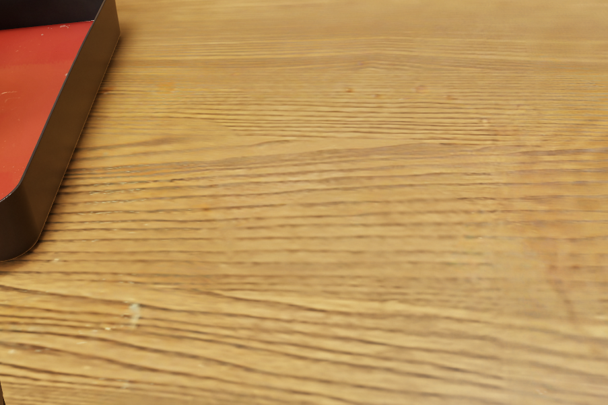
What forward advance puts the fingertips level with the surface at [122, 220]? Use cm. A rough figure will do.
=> Roughly 25 cm.
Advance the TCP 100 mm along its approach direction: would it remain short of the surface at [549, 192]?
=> Yes
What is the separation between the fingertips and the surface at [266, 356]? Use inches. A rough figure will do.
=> I estimate 8 in.
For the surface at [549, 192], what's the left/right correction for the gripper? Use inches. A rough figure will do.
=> 5 in to the right to line up with the surface at [549, 192].
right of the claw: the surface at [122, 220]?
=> No
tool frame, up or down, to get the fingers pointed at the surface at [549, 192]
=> In the gripper's frame, the vertical direction toward the surface at [549, 192] is down.
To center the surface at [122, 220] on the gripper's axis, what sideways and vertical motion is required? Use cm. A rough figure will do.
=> The in-plane displacement from the gripper axis to the surface at [122, 220] amounts to 11 cm to the left and 14 cm down.
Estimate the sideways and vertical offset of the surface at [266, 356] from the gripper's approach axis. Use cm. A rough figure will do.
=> The sideways and vertical offset from the gripper's axis to the surface at [266, 356] is 2 cm to the left and 15 cm down.
